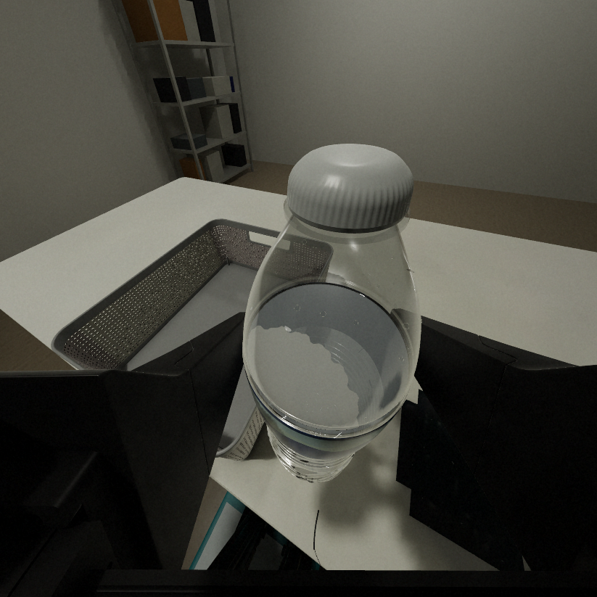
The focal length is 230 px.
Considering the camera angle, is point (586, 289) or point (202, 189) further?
point (202, 189)

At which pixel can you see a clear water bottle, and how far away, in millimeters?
(331,356), 55 millimeters

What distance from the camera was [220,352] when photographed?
0.074 m

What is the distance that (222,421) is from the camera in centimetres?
8.0

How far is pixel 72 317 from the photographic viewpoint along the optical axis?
18.01 inches

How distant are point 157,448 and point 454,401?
3.20 inches

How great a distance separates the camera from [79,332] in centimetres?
31.4

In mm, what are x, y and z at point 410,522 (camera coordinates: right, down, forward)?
(118, 234, 299)

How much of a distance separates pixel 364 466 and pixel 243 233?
17.41 inches

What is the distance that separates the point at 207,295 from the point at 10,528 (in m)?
0.491

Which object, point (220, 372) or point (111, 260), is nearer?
point (220, 372)

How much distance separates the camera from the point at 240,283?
517mm

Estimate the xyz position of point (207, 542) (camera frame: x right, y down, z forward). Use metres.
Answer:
(-0.288, 0.703, 0.786)

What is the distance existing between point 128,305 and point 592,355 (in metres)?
0.777

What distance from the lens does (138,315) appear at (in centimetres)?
38.6

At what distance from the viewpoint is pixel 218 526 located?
80.6 cm

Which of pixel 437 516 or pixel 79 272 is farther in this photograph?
pixel 79 272

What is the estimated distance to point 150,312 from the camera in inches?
15.97
